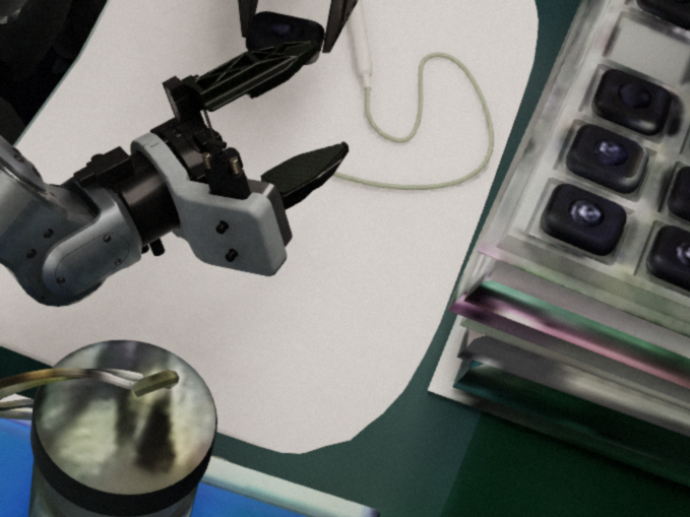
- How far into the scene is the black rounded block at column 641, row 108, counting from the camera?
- Around 120.4 centimetres.
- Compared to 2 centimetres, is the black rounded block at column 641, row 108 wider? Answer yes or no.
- Yes.
